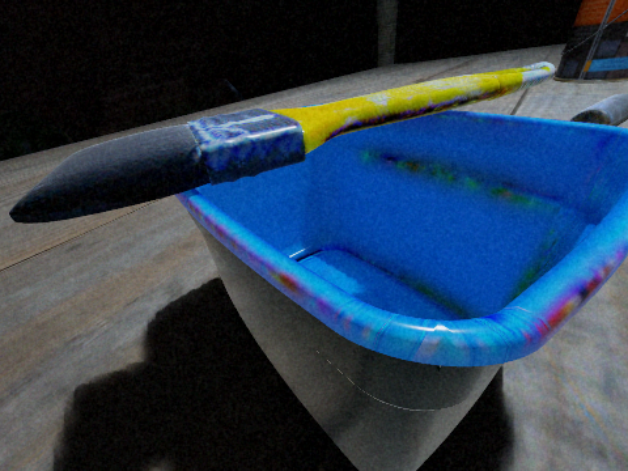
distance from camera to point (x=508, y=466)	3.7in
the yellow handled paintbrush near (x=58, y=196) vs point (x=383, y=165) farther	Point (x=383, y=165)
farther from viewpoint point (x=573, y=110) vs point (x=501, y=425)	Point (x=573, y=110)
